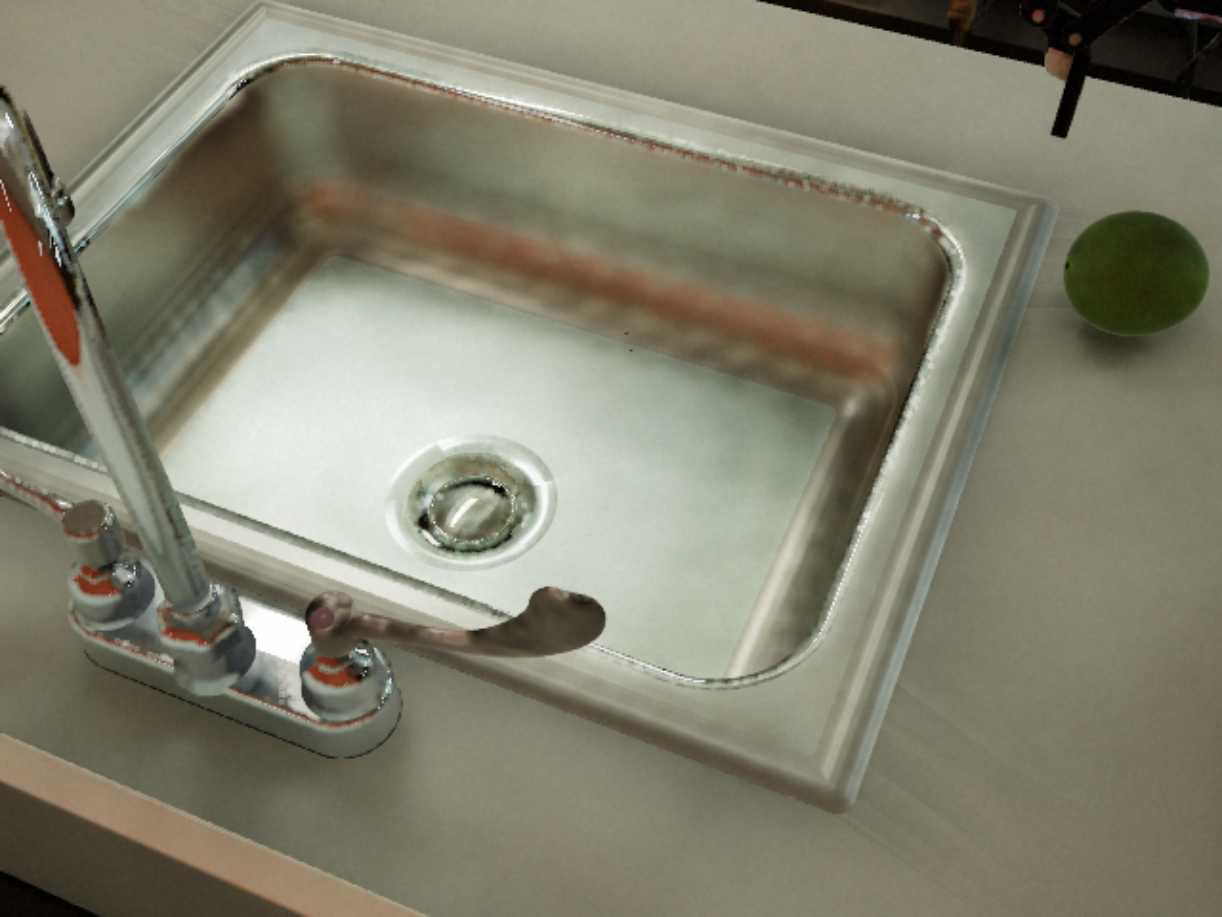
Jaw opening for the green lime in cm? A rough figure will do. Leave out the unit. 6
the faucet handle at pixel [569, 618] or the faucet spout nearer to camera faucet spout
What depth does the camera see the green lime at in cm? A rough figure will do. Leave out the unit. 62
